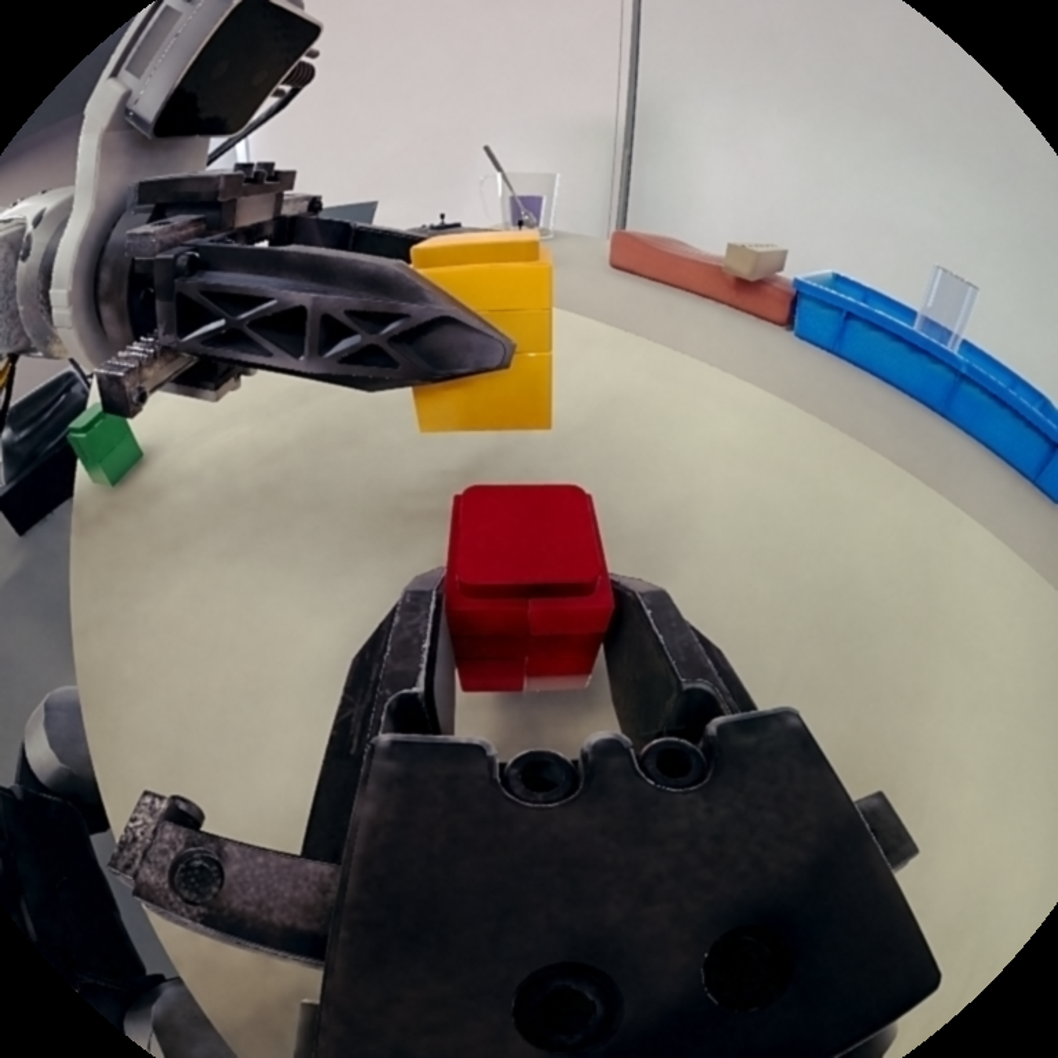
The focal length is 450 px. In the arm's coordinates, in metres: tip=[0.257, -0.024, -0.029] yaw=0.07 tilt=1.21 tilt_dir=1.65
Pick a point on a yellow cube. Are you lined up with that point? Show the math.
Yellow cube: at (504, 398)
Spot straight below the gripper: (520, 649)
Error right in the image ~ -0.004 m
Error up in the image ~ 0.021 m
Image right, in the arm's axes = (cos(yaw), sin(yaw)) = (cos(0.07), sin(0.07)) = (0.998, 0.070)
Image up, in the arm's axes = (-sin(yaw), cos(yaw)) = (-0.070, 0.998)
Move = error right * image right + error up * image up = -0.004 * (0.998, 0.070) + 0.021 * (-0.070, 0.998) = (-0.005, 0.021) m
Goal = tip + move = (0.257, -0.024) + (-0.005, 0.021) = (0.252, -0.003) m
Distance to move = sqrt((-0.005)**2 + 0.021**2) = 0.022 m
Lined up (within 0.02 m)? 0.022 >= 0.02, so no
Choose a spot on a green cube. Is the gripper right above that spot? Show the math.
Green cube: at (116, 444)
Spot straight below the gripper: (520, 649)
Error right in the image ~ -0.239 m
Error up in the image ~ 0.107 m
Image right, in the arm's axes = (cos(yaw), sin(yaw)) = (cos(0.07), sin(0.07)) = (0.998, 0.070)
Image up, in the arm's axes = (-sin(yaw), cos(yaw)) = (-0.070, 0.998)
Move = error right * image right + error up * image up = -0.239 * (0.998, 0.070) + 0.107 * (-0.070, 0.998) = (-0.246, 0.090) m
Goal = tip + move = (0.257, -0.024) + (-0.246, 0.090) = (0.011, 0.066) m
Distance to move = sqrt((-0.246)**2 + 0.090**2) = 0.262 m
Lined up (within 0.02 m)? 0.262 >= 0.02, so no
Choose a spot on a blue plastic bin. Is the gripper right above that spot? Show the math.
Blue plastic bin: at (853, 306)
Spot straight below the gripper: (520, 649)
Error right in the image ~ 0.301 m
Error up in the image ~ 0.261 m
Image right, in the arm's axes = (cos(yaw), sin(yaw)) = (cos(0.07), sin(0.07)) = (0.998, 0.070)
Image up, in the arm's axes = (-sin(yaw), cos(yaw)) = (-0.070, 0.998)
Move = error right * image right + error up * image up = 0.301 * (0.998, 0.070) + 0.261 * (-0.070, 0.998) = (0.282, 0.282) m
Goal = tip + move = (0.257, -0.024) + (0.282, 0.282) = (0.539, 0.258) m
Distance to move = sqrt(0.282**2 + 0.282**2) = 0.399 m
Lined up (within 0.02 m)? 0.399 >= 0.02, so no
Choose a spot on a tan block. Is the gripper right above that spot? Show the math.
Tan block: at (750, 256)
Spot straight below the gripper: (520, 649)
Error right in the image ~ 0.225 m
Error up in the image ~ 0.336 m
Image right, in the arm's axes = (cos(yaw), sin(yaw)) = (cos(0.07), sin(0.07)) = (0.998, 0.070)
Image up, in the arm's axes = (-sin(yaw), cos(yaw)) = (-0.070, 0.998)
Move = error right * image right + error up * image up = 0.225 * (0.998, 0.070) + 0.336 * (-0.070, 0.998) = (0.201, 0.351) m
Goal = tip + move = (0.257, -0.024) + (0.201, 0.351) = (0.458, 0.327) m
Distance to move = sqrt(0.201**2 + 0.351**2) = 0.404 m
Lined up (within 0.02 m)? 0.404 >= 0.02, so no
